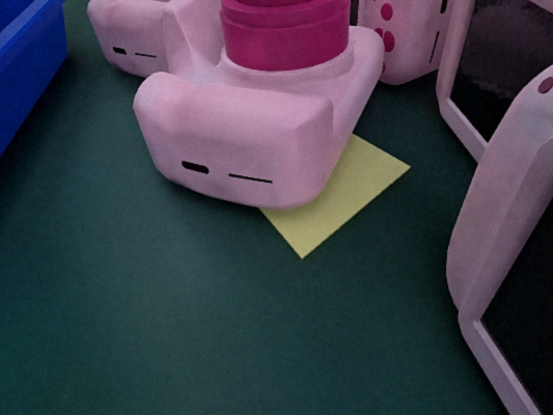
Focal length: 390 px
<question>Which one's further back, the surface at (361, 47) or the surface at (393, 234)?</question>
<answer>The surface at (361, 47).</answer>
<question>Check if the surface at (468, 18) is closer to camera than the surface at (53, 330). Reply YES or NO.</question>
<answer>NO.</answer>
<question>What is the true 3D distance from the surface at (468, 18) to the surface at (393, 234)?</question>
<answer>2.4 inches.</answer>
